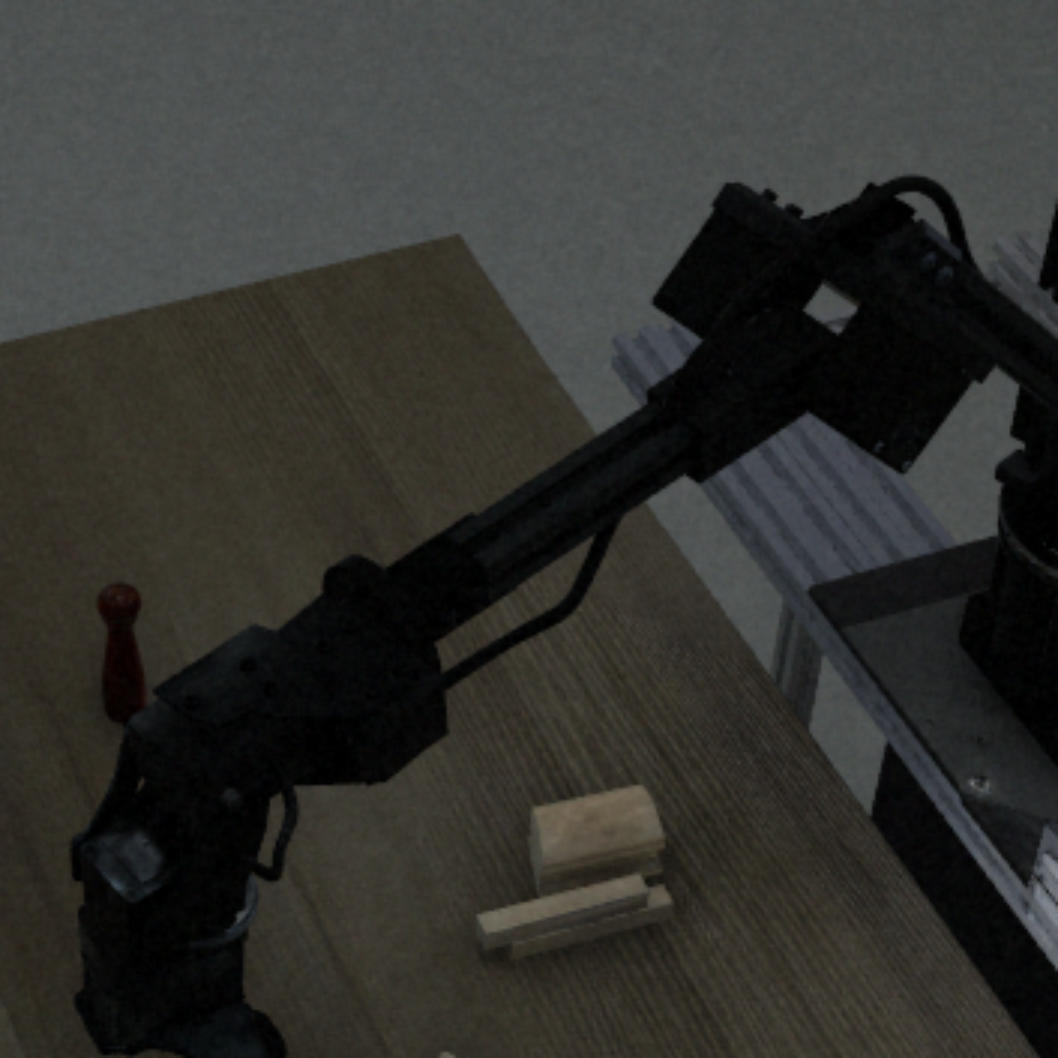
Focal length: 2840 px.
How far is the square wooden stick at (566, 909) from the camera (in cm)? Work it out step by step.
Real span ≈ 7.1 cm
Edges: (477, 933), (646, 889)
Span in the image = √((646 - 477)² + (933 - 889)²) = 175 px
Distance = focal length · real span / span in the image = 2840 · 7.1 / 175 = 115.2 cm
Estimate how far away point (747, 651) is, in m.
1.240
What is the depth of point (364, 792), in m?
1.188
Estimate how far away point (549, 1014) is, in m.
1.103
